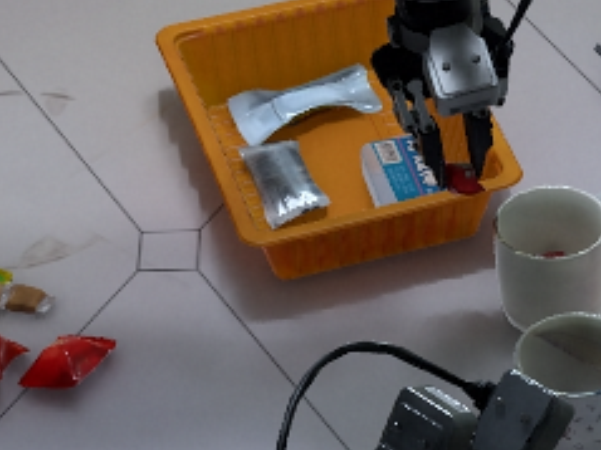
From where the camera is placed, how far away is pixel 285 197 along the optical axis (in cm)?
306.4

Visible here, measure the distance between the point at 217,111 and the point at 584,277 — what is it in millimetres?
376

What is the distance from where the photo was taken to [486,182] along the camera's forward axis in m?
2.989

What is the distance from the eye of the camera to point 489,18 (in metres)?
2.813

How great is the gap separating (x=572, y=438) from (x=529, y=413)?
0.428 meters

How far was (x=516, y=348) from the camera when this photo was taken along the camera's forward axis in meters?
2.851

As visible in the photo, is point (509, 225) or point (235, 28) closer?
point (509, 225)

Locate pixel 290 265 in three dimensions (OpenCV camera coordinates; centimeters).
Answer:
(-0.7, 2.8, 300.5)

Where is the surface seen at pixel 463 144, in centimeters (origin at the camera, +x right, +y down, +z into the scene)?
(11.7, -5.7, 306.8)

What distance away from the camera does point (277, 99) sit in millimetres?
3146

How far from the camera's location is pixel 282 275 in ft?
9.888

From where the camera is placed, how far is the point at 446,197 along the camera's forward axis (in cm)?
297.9

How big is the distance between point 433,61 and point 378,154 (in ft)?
1.010

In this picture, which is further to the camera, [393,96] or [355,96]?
[355,96]

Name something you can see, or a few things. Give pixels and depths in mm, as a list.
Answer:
- grey snack packet (282, 194): 3066 mm
- silver snack pouch (320, 94): 3146 mm
- white mug (514, 232): 2964 mm

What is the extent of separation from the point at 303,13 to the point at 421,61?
1.167ft

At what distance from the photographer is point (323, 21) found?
316.4 centimetres
